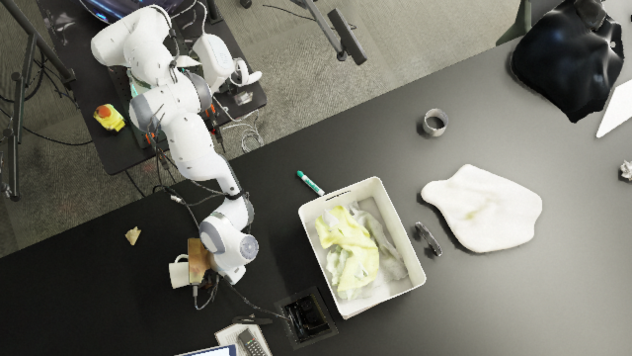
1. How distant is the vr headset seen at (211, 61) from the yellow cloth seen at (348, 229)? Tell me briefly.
Roughly 2.3 feet.
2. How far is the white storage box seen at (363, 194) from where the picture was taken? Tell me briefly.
Roughly 6.8 feet.
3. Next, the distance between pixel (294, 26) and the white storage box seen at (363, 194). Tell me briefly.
About 4.8 feet.
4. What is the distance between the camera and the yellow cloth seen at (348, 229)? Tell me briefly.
Close to 6.5 feet.
